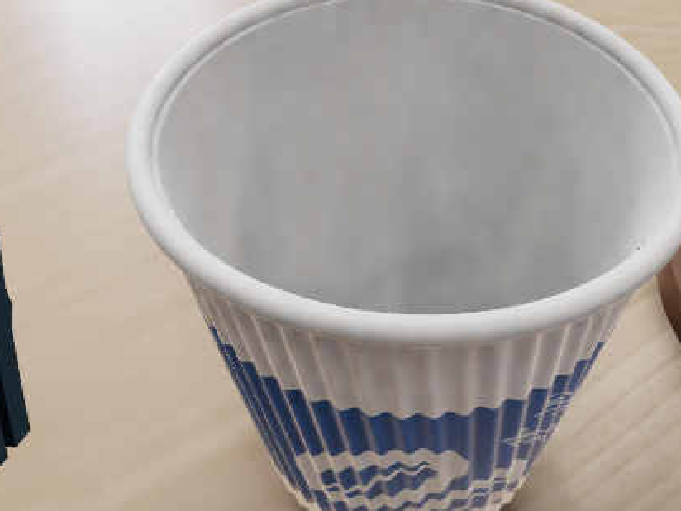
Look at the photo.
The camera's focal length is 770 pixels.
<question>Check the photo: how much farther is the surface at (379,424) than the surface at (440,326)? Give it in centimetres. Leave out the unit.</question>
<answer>2.3</answer>
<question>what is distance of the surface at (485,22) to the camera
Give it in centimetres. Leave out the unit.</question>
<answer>12.9</answer>
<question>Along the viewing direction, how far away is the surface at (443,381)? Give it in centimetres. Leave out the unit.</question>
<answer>9.0</answer>
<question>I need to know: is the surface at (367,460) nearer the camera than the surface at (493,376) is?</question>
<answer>no</answer>
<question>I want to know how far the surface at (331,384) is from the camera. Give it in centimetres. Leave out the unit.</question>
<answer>9.3</answer>
